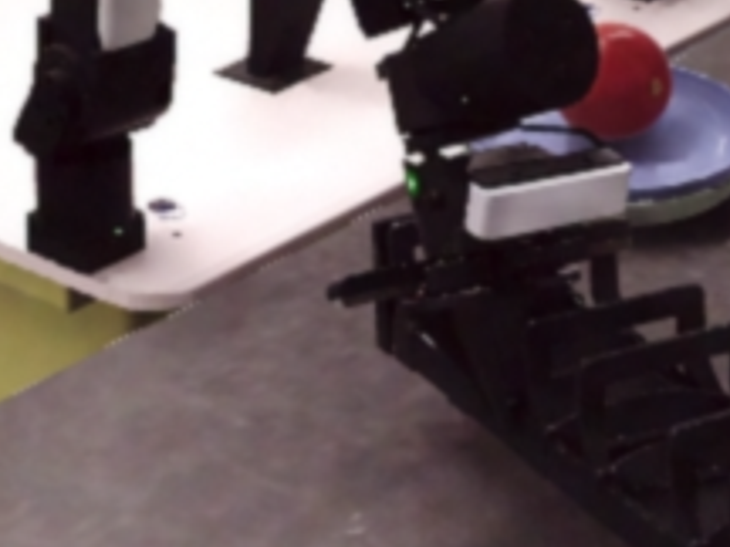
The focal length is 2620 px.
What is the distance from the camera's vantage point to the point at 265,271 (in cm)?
162.7

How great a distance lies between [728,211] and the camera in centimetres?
170.7

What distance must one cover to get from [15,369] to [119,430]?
1.534ft

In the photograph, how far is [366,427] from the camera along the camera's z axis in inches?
57.49

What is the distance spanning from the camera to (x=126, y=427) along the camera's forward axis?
1.46 metres

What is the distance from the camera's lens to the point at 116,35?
1525 millimetres

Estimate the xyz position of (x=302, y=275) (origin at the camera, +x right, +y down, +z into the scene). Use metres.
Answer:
(-0.039, 0.001, 1.624)

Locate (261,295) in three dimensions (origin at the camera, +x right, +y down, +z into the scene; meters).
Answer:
(-0.063, 0.013, 1.599)

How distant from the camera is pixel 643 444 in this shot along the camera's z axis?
1.32 m

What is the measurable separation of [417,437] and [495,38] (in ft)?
0.94

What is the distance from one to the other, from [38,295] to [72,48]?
0.711 feet

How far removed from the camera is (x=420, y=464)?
1.43 meters

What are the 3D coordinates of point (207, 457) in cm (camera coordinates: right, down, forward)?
(-8.6, 10.1, 143.0)

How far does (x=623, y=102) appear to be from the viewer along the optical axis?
1715 mm

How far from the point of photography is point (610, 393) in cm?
137.9
